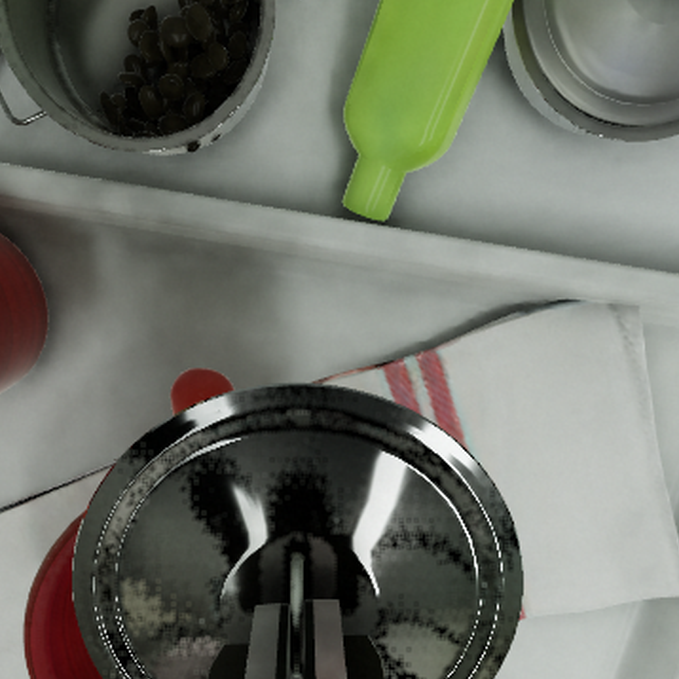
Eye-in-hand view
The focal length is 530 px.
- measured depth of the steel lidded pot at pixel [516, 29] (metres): 0.198
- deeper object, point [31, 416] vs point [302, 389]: point [31, 416]
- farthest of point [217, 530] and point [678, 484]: point [678, 484]
